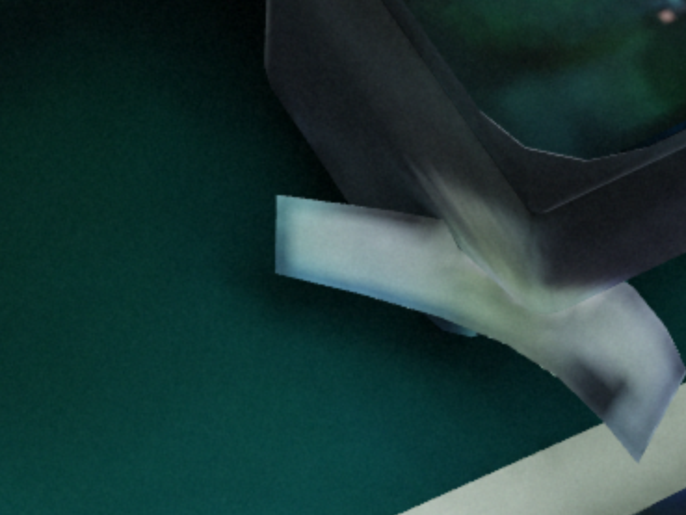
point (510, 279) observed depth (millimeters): 568
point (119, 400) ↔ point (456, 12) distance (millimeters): 64
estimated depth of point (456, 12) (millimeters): 602
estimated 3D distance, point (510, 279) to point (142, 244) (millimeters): 63
